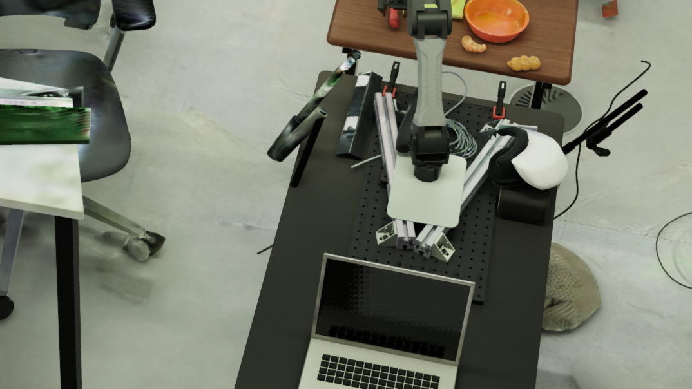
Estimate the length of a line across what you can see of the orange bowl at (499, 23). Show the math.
True size: about 15.9 cm
Opposite edges: (466, 18), (528, 18)
Apparent size = 528 - 466 = 62 px
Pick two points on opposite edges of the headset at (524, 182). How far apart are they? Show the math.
True size: about 21.5 cm
Opposite edges: (521, 220), (529, 125)
Apparent size = sqrt((529 - 521)^2 + (220 - 125)^2) = 95 px
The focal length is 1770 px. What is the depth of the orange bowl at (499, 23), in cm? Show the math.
Depth = focal length * true size / apparent size = 1770 * 15.9 / 62 = 453.9 cm
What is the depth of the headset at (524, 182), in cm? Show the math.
Depth = focal length * true size / apparent size = 1770 * 21.5 / 95 = 400.6 cm
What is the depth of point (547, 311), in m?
4.699
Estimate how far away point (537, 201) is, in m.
3.934
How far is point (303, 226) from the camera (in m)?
3.885
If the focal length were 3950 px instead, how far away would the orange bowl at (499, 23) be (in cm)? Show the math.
Depth = focal length * true size / apparent size = 3950 * 15.9 / 62 = 1013.0 cm
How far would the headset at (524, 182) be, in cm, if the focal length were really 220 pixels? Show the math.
Depth = focal length * true size / apparent size = 220 * 21.5 / 95 = 49.8 cm
